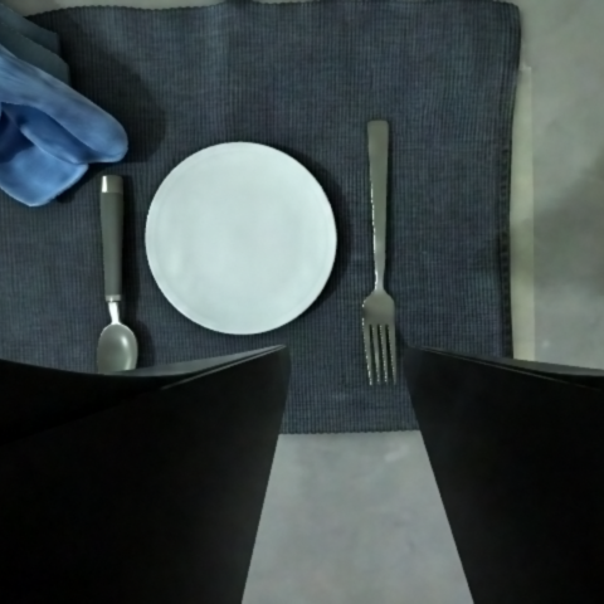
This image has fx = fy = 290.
range to the white plate seen at <220, 266>: 21.5cm
the silver utensil seen at <120, 357> offset left or right of the fingertips: 17.3cm left
fingertip-to-spot at <29, 258> distance: 27.7cm
forward fingertip travel left to the silver utensil seen at <120, 357>: 8.3cm
